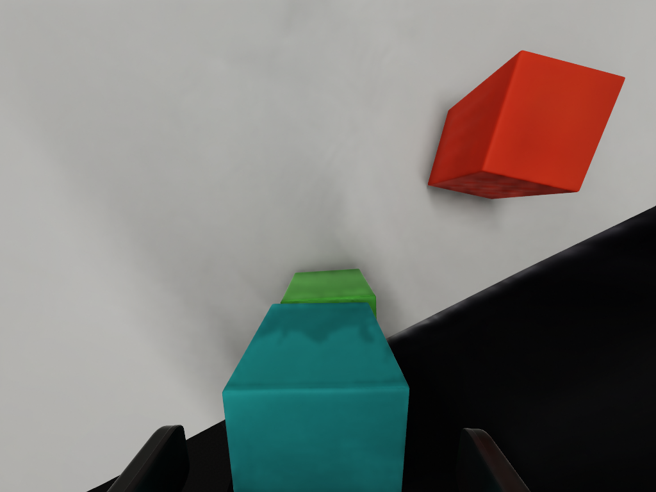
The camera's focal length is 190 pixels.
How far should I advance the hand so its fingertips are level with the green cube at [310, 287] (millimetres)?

Roughly 57 millimetres ahead of the tips.

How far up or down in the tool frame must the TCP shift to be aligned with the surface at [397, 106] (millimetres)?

It's 147 millimetres up.

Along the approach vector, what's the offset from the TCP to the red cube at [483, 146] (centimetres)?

Looks like 4.7 centimetres.

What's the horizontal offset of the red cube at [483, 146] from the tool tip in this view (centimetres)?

8.2 centimetres right, more or less.

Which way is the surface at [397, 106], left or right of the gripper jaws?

For the surface at [397, 106], it's right.

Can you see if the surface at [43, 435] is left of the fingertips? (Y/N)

Y.

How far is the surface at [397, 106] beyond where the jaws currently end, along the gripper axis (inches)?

3.9 inches along the approach axis.

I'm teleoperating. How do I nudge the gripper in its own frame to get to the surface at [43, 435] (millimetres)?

Move 270 millimetres left, 139 millimetres down and 86 millimetres forward.

